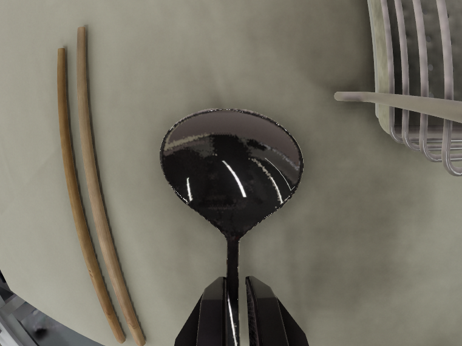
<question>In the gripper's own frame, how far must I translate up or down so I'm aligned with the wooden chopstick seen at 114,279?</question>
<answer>3.6 cm down</answer>
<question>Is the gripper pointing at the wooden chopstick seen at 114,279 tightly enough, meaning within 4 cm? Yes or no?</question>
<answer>no</answer>
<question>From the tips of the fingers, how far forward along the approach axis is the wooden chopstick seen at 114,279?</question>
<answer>around 3.6 cm</answer>
